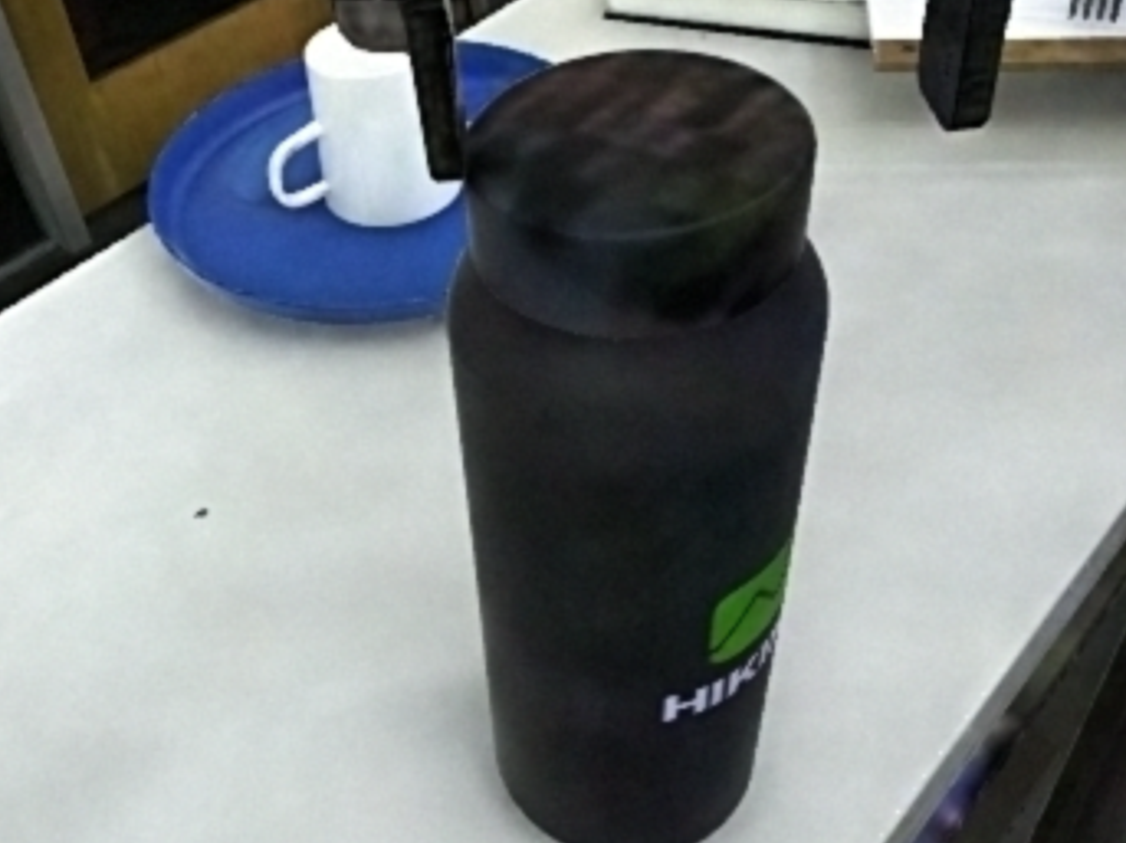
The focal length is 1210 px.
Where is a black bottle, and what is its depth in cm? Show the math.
Pixel: (615, 624)
Endpoints: (472, 554), (790, 548)
Span in pixels = sqrt((790 - 472)**2 + (554 - 548)**2) = 318 px
True span ~ 7.5 cm
Distance from the camera = focal length * true span / span in pixels = 1210 * 7.5 / 318 = 28.5 cm
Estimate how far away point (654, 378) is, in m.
0.230
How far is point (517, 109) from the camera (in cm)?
24.5
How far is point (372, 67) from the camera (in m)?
0.565
